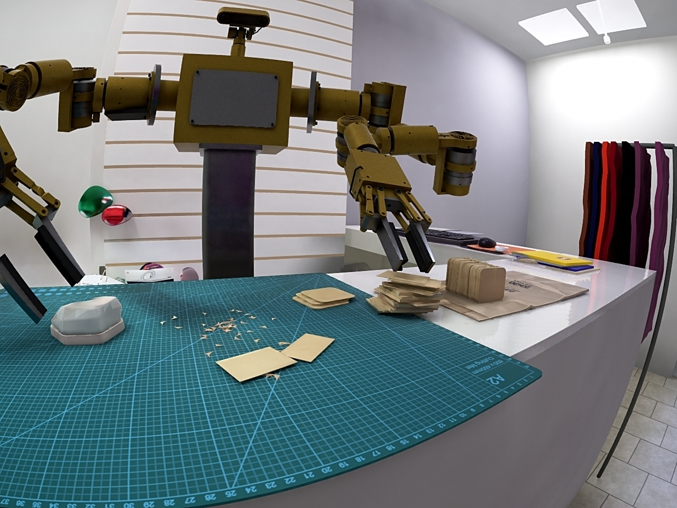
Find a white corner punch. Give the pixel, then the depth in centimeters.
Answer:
(84, 318), 24.2 centimeters

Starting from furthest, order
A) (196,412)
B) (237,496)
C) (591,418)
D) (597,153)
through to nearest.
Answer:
(597,153)
(591,418)
(196,412)
(237,496)

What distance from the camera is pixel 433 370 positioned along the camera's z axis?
0.846 feet

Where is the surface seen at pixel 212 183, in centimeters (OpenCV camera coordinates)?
(-32.5, -18.2, 81.1)

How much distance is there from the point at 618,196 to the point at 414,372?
132.0cm

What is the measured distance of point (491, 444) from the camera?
0.31 metres

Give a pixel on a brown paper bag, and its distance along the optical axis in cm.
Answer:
(529, 295), 49.6 cm

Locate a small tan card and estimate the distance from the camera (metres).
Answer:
[305,353], 0.281 metres

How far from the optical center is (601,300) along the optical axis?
0.46 meters

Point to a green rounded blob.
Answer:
(98, 193)

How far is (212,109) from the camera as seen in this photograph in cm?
76.2

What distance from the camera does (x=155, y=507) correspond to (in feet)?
0.34

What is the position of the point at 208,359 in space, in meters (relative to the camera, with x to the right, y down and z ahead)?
(-0.110, 0.089, 0.258)

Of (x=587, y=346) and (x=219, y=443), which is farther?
(x=587, y=346)

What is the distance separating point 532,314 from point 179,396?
0.43m

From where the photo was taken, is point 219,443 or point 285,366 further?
point 285,366

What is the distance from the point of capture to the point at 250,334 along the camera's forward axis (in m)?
0.32

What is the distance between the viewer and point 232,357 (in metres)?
0.26

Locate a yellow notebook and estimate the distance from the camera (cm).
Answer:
(563, 261), 74.6 cm

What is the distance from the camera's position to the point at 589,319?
39.9 cm

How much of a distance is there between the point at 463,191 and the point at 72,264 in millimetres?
772

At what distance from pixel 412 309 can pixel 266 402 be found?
0.760 ft
